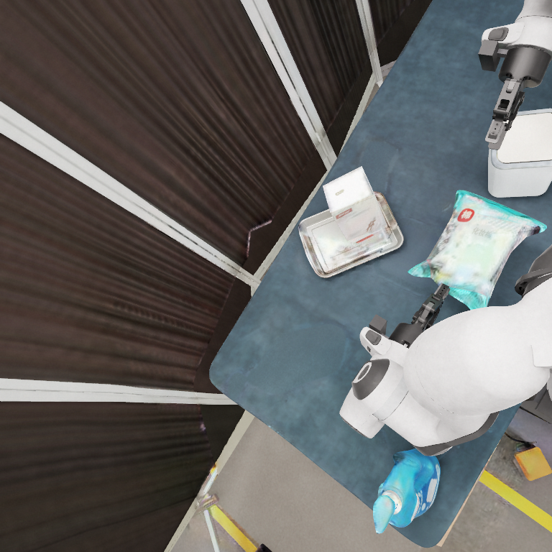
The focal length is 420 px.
Of the two, the white cardboard box seen at x=365, y=216 and the yellow-orange block seen at x=528, y=461, which is closest to the camera? The white cardboard box.
hey which is further back, the point at x=544, y=209 or the point at x=129, y=209 The point at x=129, y=209.
Looking at this photo, what's the depth of the silver metal tray seen at x=318, y=247? (in inches) 47.7 inches.
